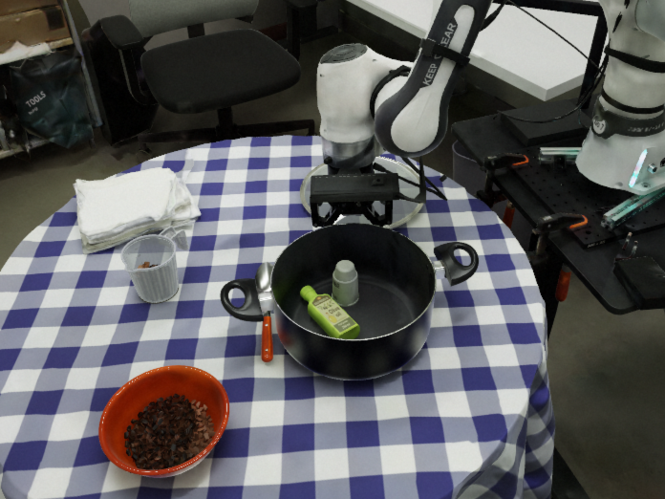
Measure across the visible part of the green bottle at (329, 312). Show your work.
Actual size ≈ 4.3 cm
Edge pixels: (318, 324), (338, 304)
Size in pixels = √((338 - 318)² + (324 - 304)²) = 28 px
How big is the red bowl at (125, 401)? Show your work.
Actual size ≈ 16.2 cm
Edge pixels: (118, 467), (210, 374)
Size in pixels = √((210 - 118)² + (467 - 374)²) = 131 px
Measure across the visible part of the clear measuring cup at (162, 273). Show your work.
Actual size ≈ 10.8 cm
Edge pixels: (149, 235), (171, 298)
Size in pixels = √((171 - 149)² + (298 - 235)²) = 67 px
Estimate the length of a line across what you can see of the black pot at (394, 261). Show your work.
Actual size ≈ 25.7 cm
Edge pixels: (294, 240), (427, 334)
Size in pixels = √((427 - 294)² + (334 - 240)²) = 163 px
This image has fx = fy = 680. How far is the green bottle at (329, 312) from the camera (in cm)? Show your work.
Depth = focal length · actual size / size in pixels = 680 · 4.3 / 28 = 104.4 cm
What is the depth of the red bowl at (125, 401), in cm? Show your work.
Depth = focal length · actual size / size in pixels = 680 · 16.2 / 131 = 84.1 cm
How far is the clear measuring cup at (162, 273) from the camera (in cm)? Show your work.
Depth = focal length · actual size / size in pixels = 680 · 10.8 / 67 = 109.6 cm
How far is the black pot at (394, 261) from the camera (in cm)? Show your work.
Depth = focal length · actual size / size in pixels = 680 · 25.7 / 163 = 107.2 cm
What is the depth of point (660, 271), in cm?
113.1
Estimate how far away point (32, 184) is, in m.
2.549
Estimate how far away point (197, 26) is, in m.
2.463
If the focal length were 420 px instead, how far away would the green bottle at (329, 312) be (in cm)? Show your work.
Depth = focal length · actual size / size in pixels = 420 · 4.3 / 28 = 64.5 cm
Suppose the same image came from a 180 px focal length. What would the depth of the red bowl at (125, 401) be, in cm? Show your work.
Depth = focal length · actual size / size in pixels = 180 · 16.2 / 131 = 22.3 cm
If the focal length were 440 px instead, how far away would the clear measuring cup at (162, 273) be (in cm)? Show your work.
Depth = focal length · actual size / size in pixels = 440 · 10.8 / 67 = 70.9 cm
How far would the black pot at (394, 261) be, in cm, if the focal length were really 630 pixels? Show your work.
Depth = focal length · actual size / size in pixels = 630 · 25.7 / 163 = 99.3 cm
